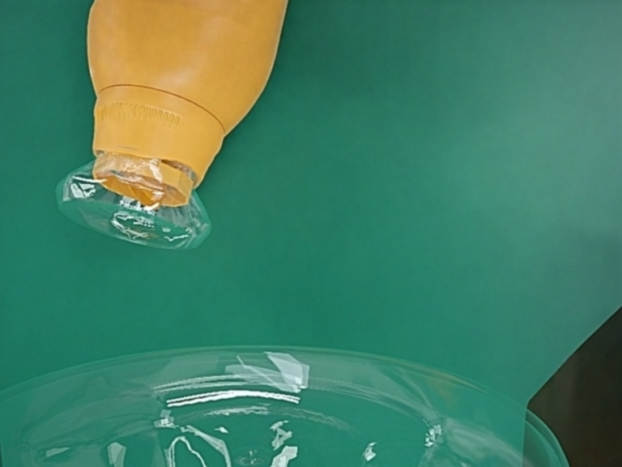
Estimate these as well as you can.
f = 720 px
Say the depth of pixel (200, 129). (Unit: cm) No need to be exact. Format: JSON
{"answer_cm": 30}
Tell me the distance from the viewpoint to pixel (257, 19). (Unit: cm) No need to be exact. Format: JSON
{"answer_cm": 31}
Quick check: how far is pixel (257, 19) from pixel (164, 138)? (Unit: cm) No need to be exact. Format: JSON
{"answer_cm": 7}
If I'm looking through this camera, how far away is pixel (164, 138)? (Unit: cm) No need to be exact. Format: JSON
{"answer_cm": 29}
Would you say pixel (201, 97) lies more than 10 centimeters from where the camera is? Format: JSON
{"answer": true}
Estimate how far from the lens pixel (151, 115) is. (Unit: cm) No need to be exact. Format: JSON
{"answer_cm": 29}
